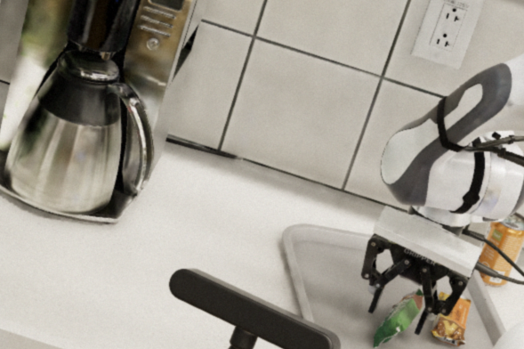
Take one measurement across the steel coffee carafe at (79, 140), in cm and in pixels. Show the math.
Physical span ≈ 19.3 cm
Edge pixels: (18, 125), (153, 160)
Span in the image = √((153 - 18)² + (160 - 125)²) = 139 px
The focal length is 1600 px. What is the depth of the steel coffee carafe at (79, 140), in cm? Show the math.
Depth = focal length · physical span / span in the image = 1600 · 19.3 / 139 = 222.2 cm
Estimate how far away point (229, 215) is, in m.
2.317
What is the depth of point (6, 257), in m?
2.053
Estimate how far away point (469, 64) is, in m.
2.375
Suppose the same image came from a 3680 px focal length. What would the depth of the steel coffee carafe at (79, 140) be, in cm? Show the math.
Depth = focal length · physical span / span in the image = 3680 · 19.3 / 139 = 511.0 cm
